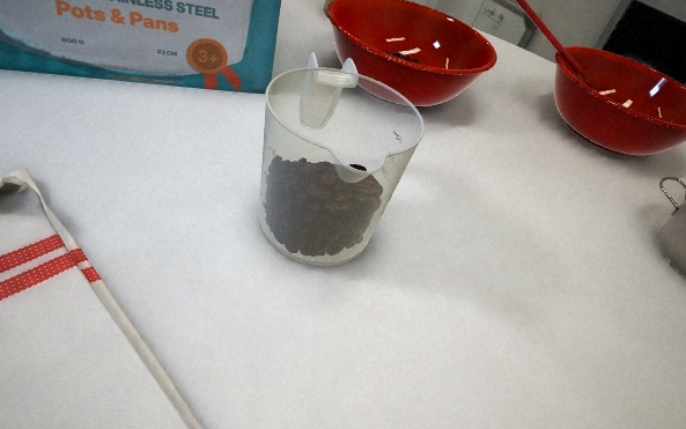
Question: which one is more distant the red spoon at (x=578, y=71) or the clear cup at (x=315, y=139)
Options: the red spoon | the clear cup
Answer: the red spoon

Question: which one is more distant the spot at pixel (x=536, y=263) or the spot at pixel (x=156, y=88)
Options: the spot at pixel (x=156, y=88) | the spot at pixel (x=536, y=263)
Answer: the spot at pixel (x=156, y=88)

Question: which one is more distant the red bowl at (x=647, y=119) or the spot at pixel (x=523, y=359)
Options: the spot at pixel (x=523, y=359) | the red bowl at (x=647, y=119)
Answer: the red bowl at (x=647, y=119)

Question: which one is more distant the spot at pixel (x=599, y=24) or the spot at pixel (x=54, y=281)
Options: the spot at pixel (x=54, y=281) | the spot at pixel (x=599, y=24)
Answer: the spot at pixel (x=599, y=24)

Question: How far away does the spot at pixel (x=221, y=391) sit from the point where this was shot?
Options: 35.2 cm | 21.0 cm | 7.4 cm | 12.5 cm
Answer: 21.0 cm

